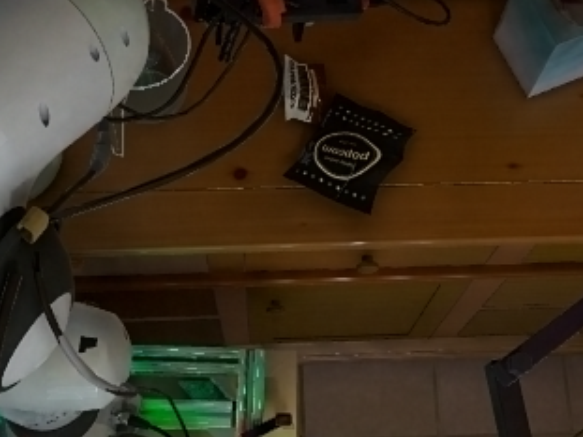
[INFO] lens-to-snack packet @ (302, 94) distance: 117.3cm.
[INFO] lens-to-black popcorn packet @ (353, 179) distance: 112.6cm.
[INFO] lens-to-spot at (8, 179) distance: 48.9cm.
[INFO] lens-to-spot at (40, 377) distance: 77.3cm.
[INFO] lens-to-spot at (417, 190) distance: 116.8cm.
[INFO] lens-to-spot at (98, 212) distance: 114.4cm.
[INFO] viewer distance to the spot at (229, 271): 139.1cm.
